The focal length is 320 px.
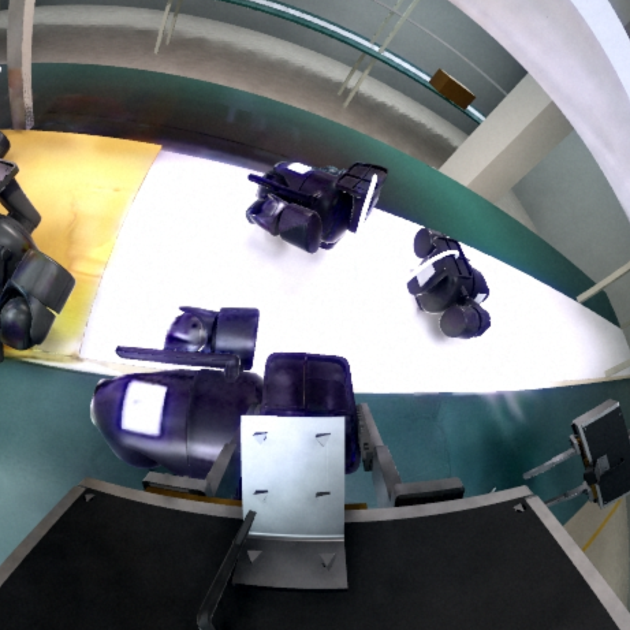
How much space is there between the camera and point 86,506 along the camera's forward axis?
0.236 feet

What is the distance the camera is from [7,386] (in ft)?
0.780

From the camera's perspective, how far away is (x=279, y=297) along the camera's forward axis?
0.467 m

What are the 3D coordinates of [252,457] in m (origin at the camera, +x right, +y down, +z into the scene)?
(-0.017, 0.037, 0.077)

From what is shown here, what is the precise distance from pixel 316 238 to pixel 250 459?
15.34 inches

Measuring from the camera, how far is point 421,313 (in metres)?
0.595

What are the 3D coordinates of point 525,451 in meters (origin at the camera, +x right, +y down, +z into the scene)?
(0.463, 0.303, 0.554)

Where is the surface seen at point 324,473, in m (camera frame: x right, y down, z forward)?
(0.002, 0.041, 0.076)

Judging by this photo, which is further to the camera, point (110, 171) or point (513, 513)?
point (110, 171)

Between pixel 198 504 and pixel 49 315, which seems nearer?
pixel 198 504

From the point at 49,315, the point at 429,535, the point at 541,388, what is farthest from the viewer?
the point at 541,388

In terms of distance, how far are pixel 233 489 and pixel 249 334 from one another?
0.156 m

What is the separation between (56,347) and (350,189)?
41.4 cm

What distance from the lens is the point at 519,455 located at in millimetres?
540

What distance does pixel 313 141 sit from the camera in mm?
743

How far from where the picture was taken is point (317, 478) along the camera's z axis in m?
0.075

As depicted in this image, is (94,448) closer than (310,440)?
No

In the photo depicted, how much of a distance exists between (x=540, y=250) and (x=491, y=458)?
1.242 meters

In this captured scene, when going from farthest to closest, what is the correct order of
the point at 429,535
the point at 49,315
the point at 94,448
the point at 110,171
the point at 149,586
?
the point at 110,171, the point at 94,448, the point at 49,315, the point at 429,535, the point at 149,586

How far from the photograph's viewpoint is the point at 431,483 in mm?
97

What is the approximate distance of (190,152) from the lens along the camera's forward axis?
534mm

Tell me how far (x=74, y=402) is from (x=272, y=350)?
0.853 ft

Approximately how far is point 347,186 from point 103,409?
0.380 metres
